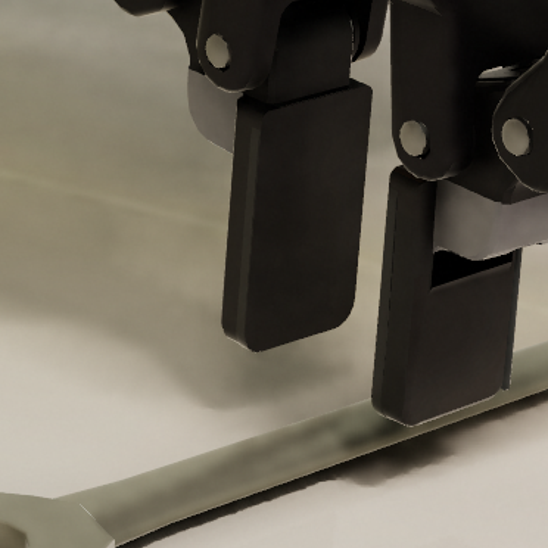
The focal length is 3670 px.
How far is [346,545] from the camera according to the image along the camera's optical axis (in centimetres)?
49.9

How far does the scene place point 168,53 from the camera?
26.64 inches

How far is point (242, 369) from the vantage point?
0.550m

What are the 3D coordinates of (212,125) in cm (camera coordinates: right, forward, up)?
(-0.9, 52.2, 2.1)

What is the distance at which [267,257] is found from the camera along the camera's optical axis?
521mm

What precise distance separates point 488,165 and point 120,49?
0.666 ft

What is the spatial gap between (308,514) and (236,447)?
0.56 inches

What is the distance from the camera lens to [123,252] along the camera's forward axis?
23.16 inches

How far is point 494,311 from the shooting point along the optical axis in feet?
1.672

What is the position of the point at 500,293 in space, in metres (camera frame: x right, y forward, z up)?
(0.031, 0.509, -0.003)

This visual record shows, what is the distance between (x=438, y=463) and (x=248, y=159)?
0.052 m

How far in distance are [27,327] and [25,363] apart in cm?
1.3

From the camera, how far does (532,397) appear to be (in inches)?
21.59

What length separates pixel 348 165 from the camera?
1.726 feet
